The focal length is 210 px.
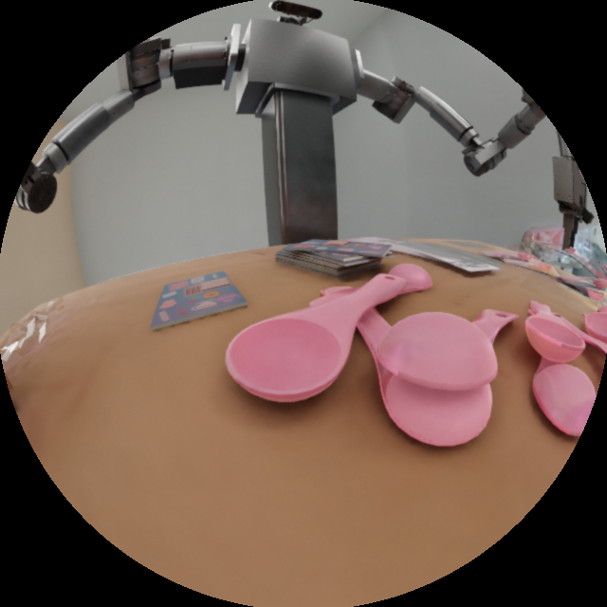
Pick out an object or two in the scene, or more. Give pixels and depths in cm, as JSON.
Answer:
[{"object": "packaged pink spoon", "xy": [538, 265], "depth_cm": 19.4}, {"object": "clear plastic bag", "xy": [413, 247], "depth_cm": 24.7}, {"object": "blue picture card", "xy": [341, 248], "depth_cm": 17.9}]

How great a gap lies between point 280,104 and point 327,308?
0.480 metres

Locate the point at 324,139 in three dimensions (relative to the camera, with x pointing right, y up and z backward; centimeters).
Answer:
(4.8, 36.5, -37.3)

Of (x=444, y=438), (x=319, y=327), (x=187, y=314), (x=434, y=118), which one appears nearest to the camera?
(x=444, y=438)

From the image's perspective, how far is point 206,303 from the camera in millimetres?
125

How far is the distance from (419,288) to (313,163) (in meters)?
0.393

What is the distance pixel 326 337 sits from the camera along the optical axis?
2.77 inches

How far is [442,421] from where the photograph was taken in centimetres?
3.7

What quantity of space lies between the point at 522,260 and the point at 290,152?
1.599ft

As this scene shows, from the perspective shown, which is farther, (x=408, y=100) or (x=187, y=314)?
(x=408, y=100)

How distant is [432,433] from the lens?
0.122 ft

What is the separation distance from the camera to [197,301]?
5.06 inches

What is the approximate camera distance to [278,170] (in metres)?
0.376

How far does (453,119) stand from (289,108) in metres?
0.485

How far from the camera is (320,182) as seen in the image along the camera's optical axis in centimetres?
41.1

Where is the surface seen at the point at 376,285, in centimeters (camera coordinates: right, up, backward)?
(4.0, 1.0, -11.1)

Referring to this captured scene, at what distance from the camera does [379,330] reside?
8.8cm

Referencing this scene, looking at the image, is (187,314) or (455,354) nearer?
(455,354)
